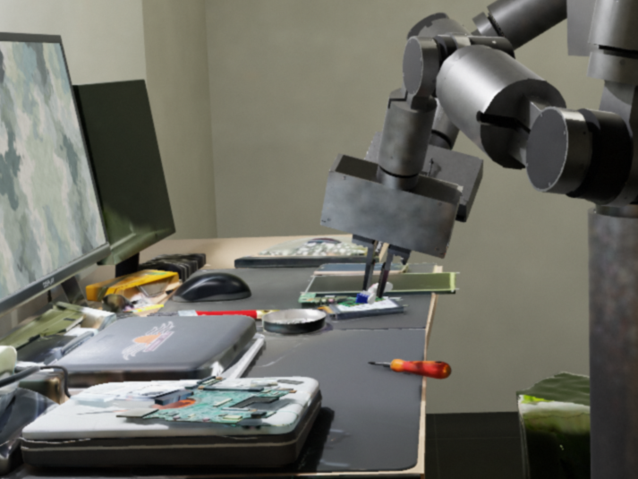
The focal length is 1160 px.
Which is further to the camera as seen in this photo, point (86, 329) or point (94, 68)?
point (94, 68)

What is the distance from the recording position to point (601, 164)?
965mm

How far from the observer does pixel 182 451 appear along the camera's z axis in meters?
1.10

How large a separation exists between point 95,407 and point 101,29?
4.093 feet

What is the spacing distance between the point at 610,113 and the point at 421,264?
1.10 meters

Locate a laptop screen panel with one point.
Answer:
(433, 281)

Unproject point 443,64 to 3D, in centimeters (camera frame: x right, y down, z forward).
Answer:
(12.4, -17.4, 114.7)

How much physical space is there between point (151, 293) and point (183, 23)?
1.48 m

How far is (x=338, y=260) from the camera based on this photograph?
82.09 inches

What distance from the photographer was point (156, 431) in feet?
3.60

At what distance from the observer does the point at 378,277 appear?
6.395 feet

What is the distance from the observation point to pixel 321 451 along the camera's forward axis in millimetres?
1132

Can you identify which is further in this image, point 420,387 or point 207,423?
point 420,387

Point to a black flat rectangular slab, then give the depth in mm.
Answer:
(262, 260), 2110 mm

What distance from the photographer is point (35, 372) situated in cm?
118.2

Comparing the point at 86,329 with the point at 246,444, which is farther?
the point at 86,329

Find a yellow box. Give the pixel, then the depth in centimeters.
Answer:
[131, 284], 182.8 centimeters

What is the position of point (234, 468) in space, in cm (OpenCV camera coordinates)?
(-7.8, 21.4, 109.8)

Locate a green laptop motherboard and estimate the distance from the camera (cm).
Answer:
(215, 397), 116.2 cm

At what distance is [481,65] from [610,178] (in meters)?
0.18

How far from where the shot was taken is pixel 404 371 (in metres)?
1.39
